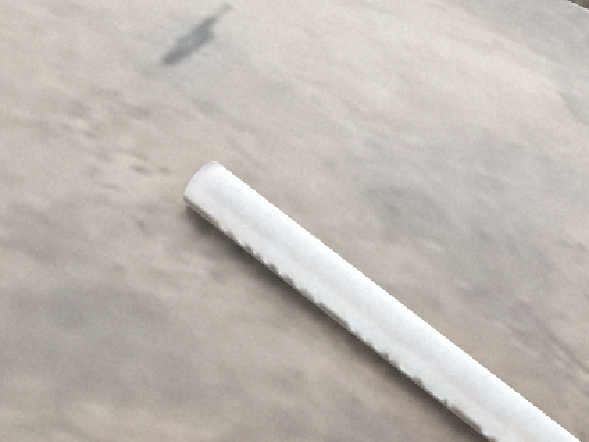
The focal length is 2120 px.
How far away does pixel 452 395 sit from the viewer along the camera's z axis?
0.55 metres

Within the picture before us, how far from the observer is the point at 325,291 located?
56.5 centimetres

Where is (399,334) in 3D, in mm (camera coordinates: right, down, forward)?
(28, 30, 557)

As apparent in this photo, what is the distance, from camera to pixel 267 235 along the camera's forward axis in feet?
1.88

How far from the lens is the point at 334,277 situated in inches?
22.25

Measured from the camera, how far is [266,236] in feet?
1.88

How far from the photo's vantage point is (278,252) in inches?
22.47

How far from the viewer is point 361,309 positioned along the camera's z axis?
0.56 metres

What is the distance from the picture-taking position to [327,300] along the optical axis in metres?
0.57

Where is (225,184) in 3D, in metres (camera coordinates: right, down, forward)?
(-0.019, -0.010, 0.579)

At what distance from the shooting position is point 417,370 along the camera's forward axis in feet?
1.82
